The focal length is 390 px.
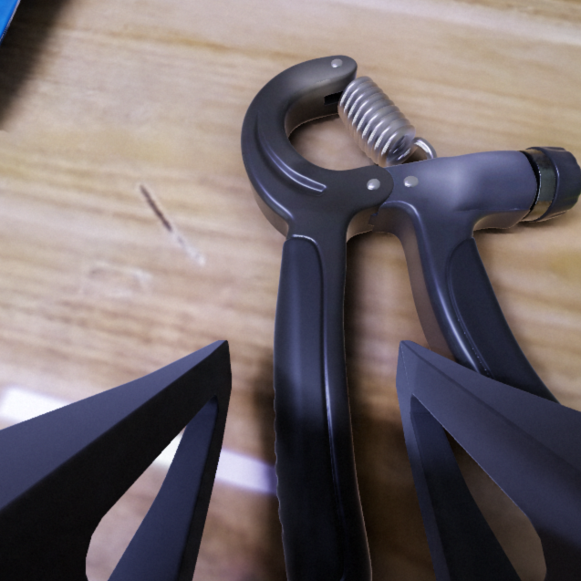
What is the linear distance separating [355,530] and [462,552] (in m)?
0.023

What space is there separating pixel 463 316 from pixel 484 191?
0.126 ft

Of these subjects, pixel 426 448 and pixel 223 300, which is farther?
pixel 223 300

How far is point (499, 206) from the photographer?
110 millimetres

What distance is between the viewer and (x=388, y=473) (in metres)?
0.109

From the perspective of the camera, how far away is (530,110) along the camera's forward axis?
0.139 metres

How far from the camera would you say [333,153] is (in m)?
0.138

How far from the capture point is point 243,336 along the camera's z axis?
0.121 meters

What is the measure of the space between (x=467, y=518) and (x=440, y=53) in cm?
15.9

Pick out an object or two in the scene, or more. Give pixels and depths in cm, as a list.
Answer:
- black grip strengthener [308,400]: 9.3 cm

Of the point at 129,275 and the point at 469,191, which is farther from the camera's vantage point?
the point at 129,275

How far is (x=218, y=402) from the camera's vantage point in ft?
0.304

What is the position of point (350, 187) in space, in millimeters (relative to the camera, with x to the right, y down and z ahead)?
(17, -30, 109)

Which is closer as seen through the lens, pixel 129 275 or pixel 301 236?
pixel 301 236

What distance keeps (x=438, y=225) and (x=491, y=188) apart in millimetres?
20

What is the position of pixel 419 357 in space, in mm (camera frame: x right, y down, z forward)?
(27, 14, 81)

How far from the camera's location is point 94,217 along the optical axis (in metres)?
0.135

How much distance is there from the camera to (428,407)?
3.03 inches
